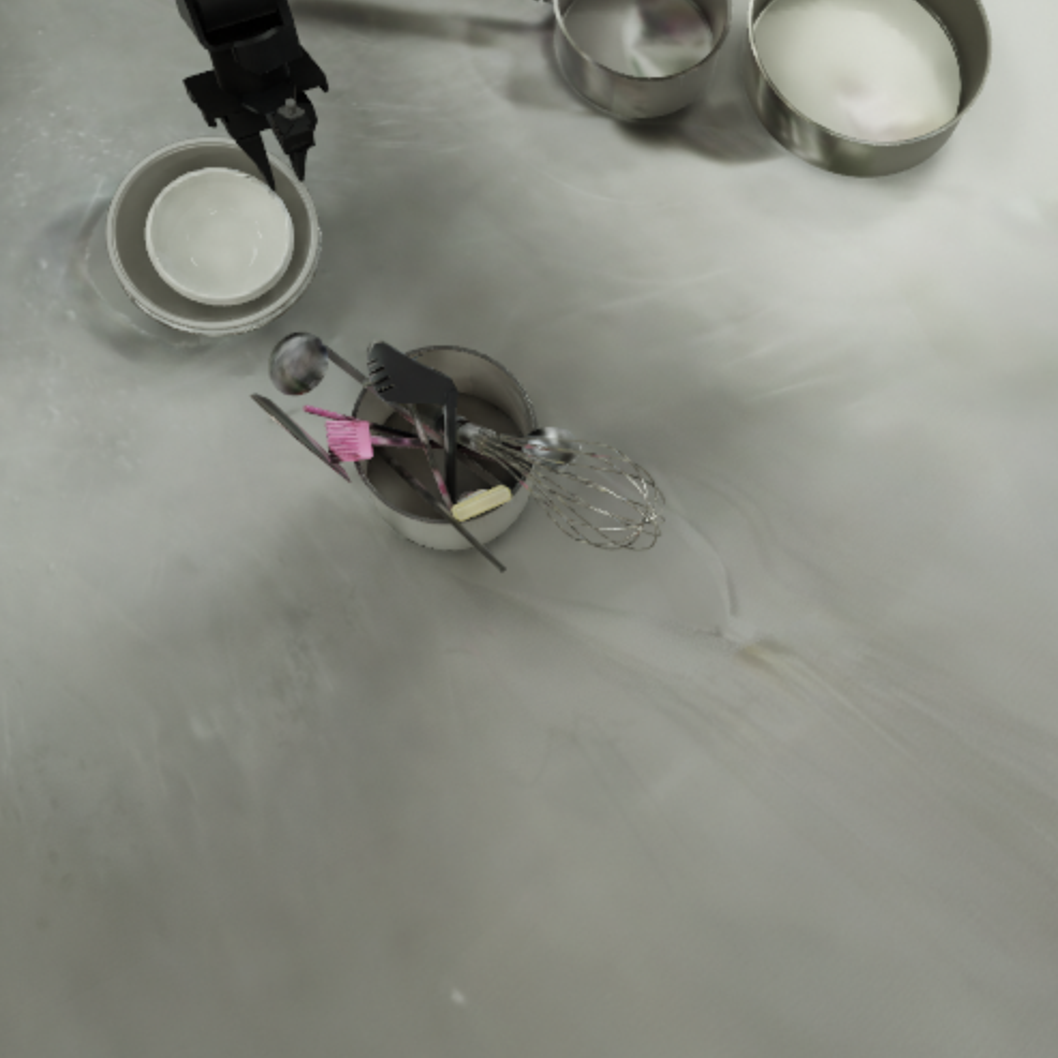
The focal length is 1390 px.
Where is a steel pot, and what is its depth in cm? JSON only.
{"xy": [900, 50], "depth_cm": 144.1}
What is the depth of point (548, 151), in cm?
135.6
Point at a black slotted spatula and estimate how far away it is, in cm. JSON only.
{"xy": [402, 389], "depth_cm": 112.0}
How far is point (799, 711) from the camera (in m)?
1.250
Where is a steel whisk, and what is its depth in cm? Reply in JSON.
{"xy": [477, 438], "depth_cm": 116.8}
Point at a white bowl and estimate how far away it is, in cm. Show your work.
Location: (213, 256)
Edge pixels: (146, 236), (293, 236)
Size in the image = 293 - 146 = 147 px
True size: about 12.2 cm
Distance from the camera = focal length * true size / size in the image = 1390 * 12.2 / 147 = 115.4 cm
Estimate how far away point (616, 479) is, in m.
1.281
